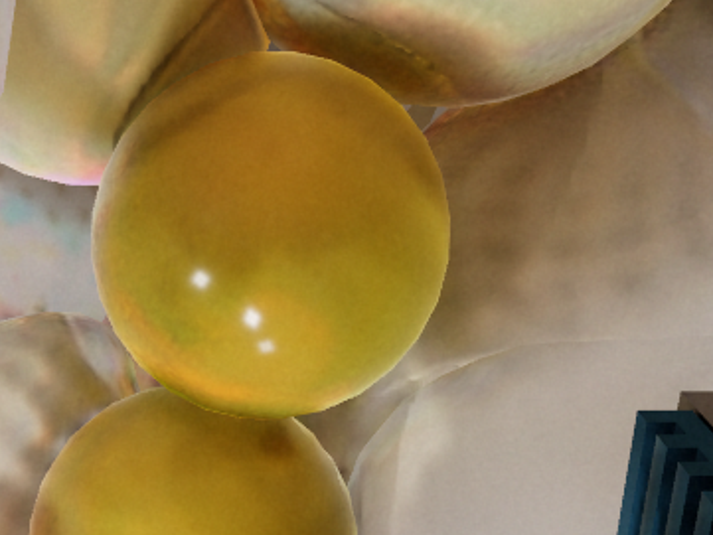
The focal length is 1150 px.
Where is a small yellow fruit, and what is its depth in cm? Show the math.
Position in the image: (267, 226)
Edges: (270, 51), (270, 418)
Span in pixels = 418 - 51 = 367 px
Physical span ~ 4.7 cm
Distance = focal length * physical span / span in pixels = 1150 * 4.7 / 367 = 14.7 cm
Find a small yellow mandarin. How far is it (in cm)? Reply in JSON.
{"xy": [162, 492], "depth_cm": 15.4}
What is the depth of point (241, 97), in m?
0.142
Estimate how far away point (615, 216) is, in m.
0.165
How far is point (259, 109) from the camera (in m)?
0.140
